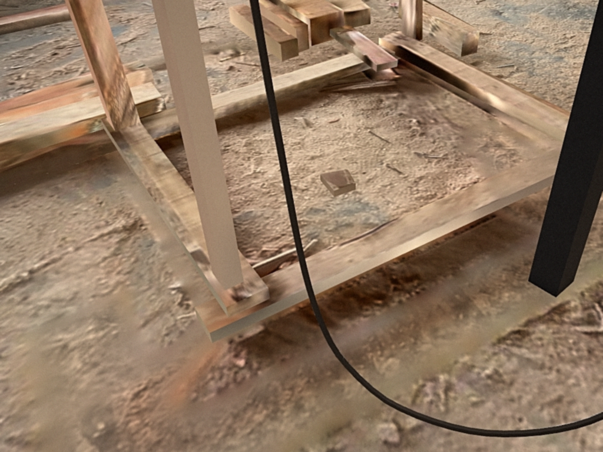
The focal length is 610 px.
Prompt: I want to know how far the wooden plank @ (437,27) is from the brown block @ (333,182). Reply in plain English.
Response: The actual distance between the wooden plank @ (437,27) and the brown block @ (333,182) is close to 61.5 cm.

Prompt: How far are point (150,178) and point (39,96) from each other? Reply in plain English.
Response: The segment joining point (150,178) and point (39,96) has a length of 42.8 cm.

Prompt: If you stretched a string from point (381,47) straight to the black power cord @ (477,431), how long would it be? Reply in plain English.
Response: As the crow flies, point (381,47) to the black power cord @ (477,431) is 95.4 cm.

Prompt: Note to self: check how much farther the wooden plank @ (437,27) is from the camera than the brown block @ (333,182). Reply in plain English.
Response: The distance from the camera to the wooden plank @ (437,27) exceeds that to the brown block @ (333,182) by 39.8 cm.

